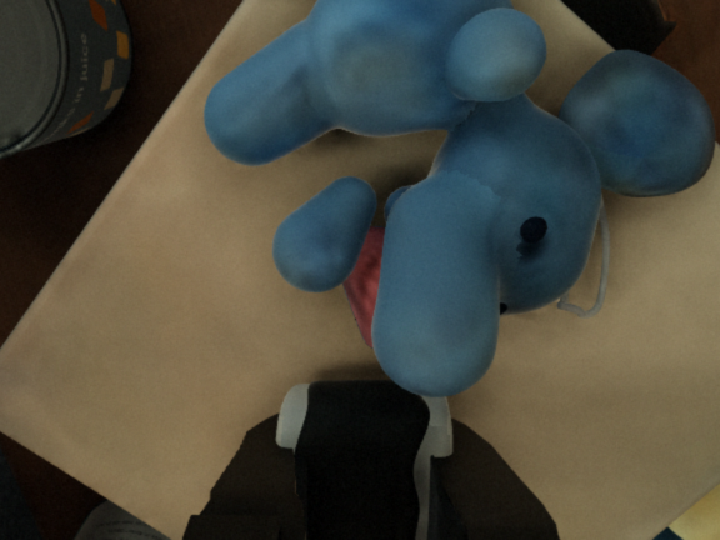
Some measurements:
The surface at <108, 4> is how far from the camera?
20.2cm
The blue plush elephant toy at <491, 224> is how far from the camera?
9.8cm
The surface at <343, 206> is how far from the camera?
10.8cm
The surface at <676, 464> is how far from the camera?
15.1cm
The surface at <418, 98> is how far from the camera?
10.1cm
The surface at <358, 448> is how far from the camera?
12.1cm
